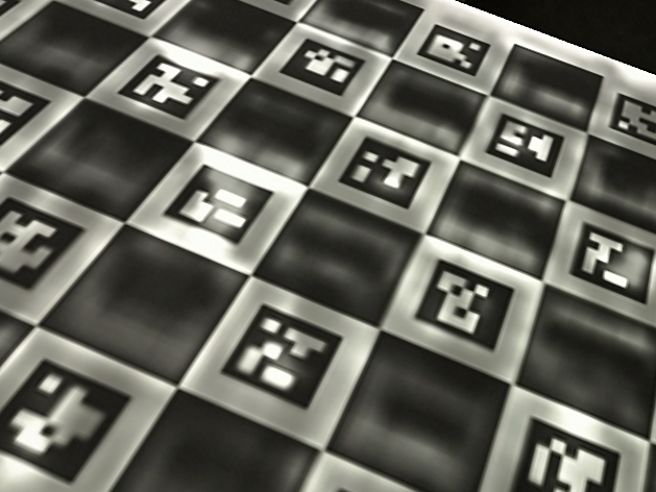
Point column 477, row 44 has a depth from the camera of 0.160 m.
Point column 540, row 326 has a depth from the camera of 0.116 m.
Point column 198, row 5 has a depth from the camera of 0.155 m.
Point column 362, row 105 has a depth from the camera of 0.143 m.
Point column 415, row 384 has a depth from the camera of 0.107 m.
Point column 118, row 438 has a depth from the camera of 0.098 m.
